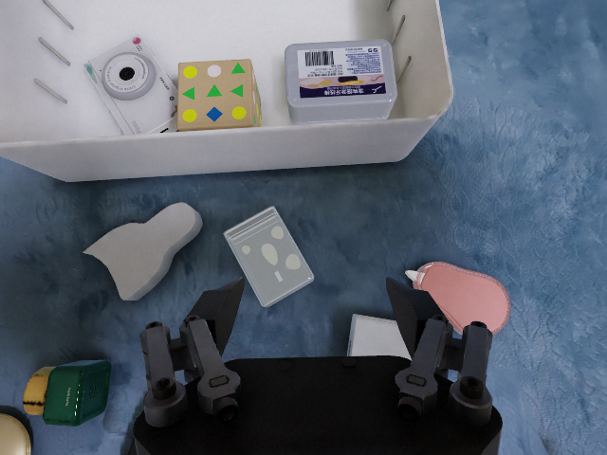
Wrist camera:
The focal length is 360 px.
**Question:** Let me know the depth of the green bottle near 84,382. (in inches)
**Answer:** 9.9

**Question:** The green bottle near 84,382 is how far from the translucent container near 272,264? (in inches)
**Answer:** 5.9

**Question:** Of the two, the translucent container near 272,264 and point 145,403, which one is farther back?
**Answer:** translucent container near 272,264

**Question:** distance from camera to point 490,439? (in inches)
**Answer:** 3.3

